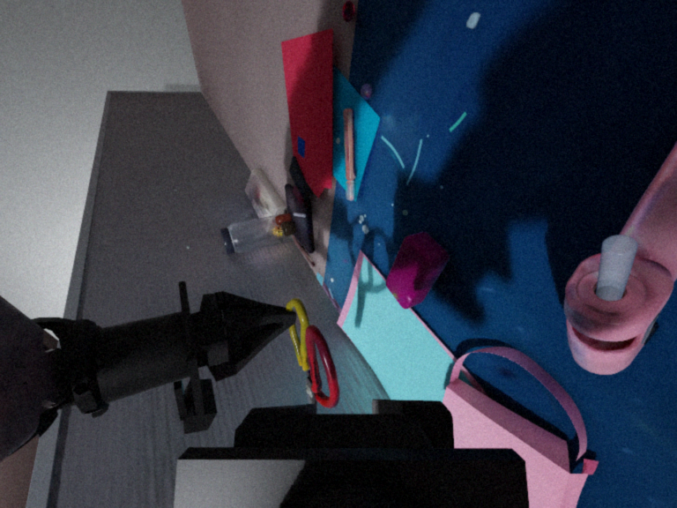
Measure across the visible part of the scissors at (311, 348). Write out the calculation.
Physical size ≈ 9.9 cm
Edge pixels: (298, 298), (328, 408)
Apparent size = √((328 - 298)² + (408 - 298)²) = 114 px
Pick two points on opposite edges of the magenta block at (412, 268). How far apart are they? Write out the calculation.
Physical size ≈ 5.0 cm
Edge pixels: (395, 258), (434, 282)
Apparent size = √((434 - 395)² + (282 - 258)²) = 46 px
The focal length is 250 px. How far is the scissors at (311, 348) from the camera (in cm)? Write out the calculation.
Distance from the camera = focal length · physical size / apparent size = 250 · 9.9 / 114 = 21.7 cm
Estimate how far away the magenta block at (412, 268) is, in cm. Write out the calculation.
Distance from the camera = focal length · physical size / apparent size = 250 · 5.0 / 46 = 27.2 cm
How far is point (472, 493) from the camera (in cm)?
7.3
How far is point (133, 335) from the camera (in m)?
0.19
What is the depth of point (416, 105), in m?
0.25
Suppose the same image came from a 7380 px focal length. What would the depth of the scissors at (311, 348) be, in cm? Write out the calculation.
Distance from the camera = focal length · physical size / apparent size = 7380 · 9.9 / 114 = 640.9 cm
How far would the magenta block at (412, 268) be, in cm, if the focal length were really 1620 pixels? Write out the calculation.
Distance from the camera = focal length · physical size / apparent size = 1620 · 5.0 / 46 = 176.1 cm
